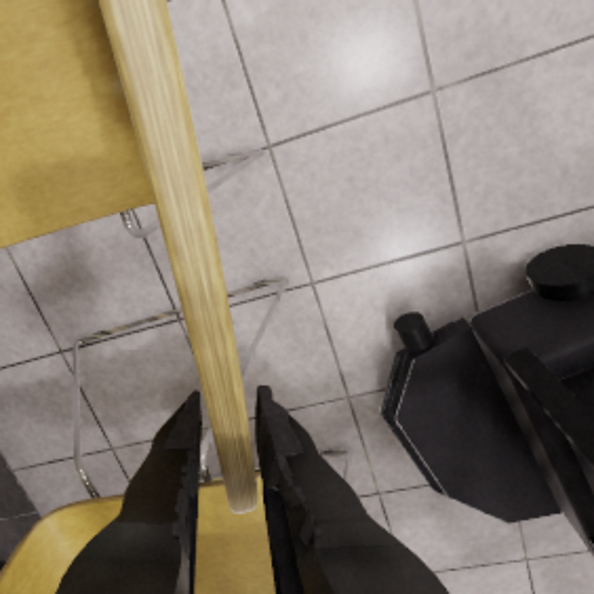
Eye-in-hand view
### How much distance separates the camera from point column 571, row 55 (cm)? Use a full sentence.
Point column 571, row 55 sits 86 centimeters from the camera.

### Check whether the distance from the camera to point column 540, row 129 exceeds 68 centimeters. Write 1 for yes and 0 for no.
1

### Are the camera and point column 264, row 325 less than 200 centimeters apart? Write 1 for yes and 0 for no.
1

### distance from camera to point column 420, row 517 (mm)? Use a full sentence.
Relative to the camera, point column 420, row 517 sits at a depth of 1345 millimeters.

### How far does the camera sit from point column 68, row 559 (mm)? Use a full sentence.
From the viewpoint of this photo, point column 68, row 559 is 706 millimeters away.

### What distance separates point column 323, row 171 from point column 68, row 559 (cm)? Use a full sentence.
The Euclidean distance from point column 323, row 171 to point column 68, row 559 measures 77 centimeters.

